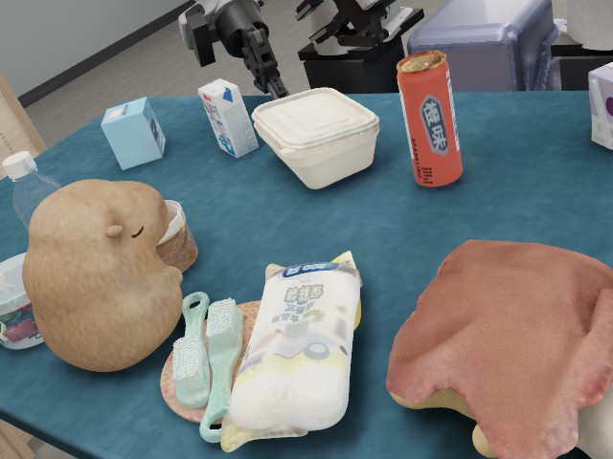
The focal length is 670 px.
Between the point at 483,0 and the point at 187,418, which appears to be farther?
the point at 483,0

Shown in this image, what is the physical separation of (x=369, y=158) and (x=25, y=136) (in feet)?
3.358

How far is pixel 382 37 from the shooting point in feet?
2.488

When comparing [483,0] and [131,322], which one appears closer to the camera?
[131,322]

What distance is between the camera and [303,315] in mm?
588

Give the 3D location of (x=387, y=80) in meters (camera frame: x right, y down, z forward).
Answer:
(0.157, -0.288, 1.294)

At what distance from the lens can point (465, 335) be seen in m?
0.448

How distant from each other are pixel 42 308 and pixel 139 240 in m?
0.108

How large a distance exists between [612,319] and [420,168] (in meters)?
0.382

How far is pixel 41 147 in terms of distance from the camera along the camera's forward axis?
5.234 feet

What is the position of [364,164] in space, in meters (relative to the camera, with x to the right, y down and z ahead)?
(0.075, -0.084, 0.867)

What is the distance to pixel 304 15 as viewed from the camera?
809 millimetres

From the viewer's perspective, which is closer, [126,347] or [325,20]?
[126,347]

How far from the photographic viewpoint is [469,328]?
45.0 centimetres

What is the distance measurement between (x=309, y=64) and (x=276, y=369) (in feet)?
2.879

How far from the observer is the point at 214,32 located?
1050 mm

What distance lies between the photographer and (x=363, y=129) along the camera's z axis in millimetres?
826

